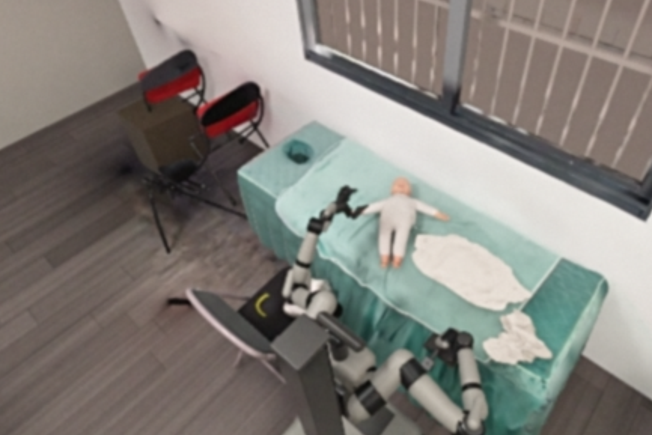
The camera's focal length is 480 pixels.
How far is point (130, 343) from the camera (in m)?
2.57
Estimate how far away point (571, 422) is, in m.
2.23
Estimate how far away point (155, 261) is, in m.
2.95
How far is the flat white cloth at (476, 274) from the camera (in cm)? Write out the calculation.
Actual span ≈ 50.9 cm
Endpoints: (417, 237), (518, 301)
Apparent span = √((518 − 417)² + (301 − 237)²) = 120 px
Distance = focal length × actual span / apparent span = 480 × 50.9 / 120 = 203.6 cm
